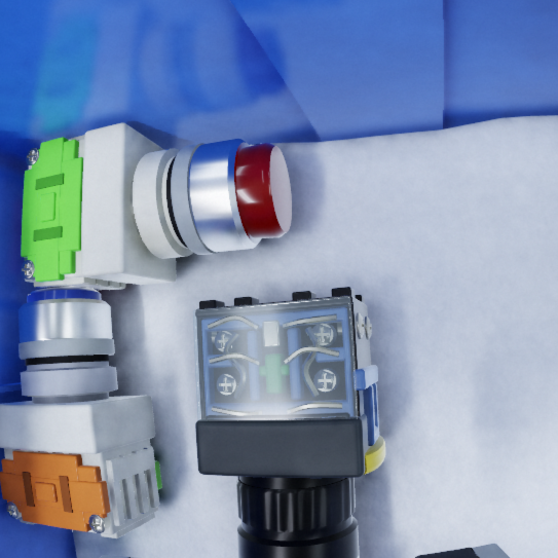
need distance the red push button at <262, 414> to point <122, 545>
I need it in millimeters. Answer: 84 millimetres.
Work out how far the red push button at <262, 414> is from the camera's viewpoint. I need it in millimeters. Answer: 101 millimetres.
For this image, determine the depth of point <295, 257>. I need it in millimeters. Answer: 133 millimetres.
